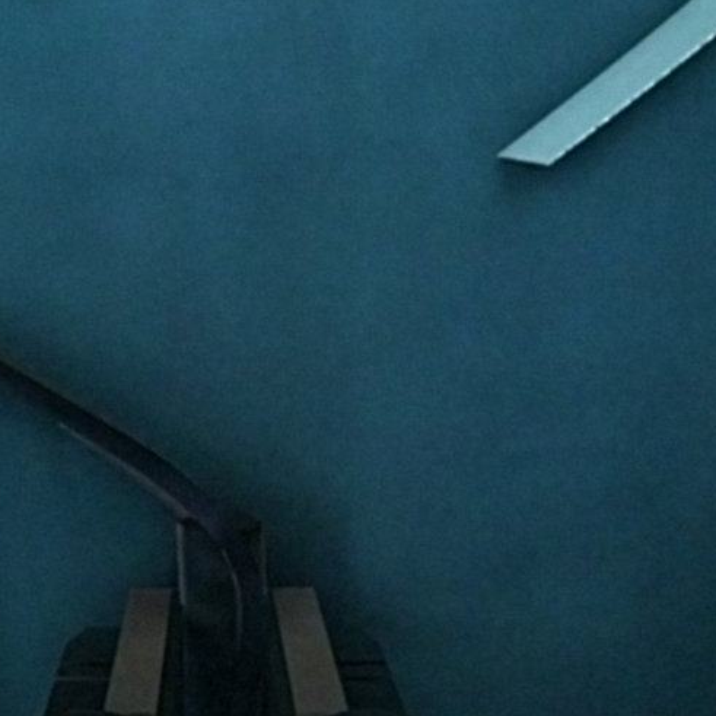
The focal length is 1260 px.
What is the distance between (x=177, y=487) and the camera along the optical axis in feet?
0.437

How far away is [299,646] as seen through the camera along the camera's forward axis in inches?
5.23

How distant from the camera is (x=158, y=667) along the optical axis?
126 millimetres

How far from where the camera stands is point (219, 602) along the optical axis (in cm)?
14.0
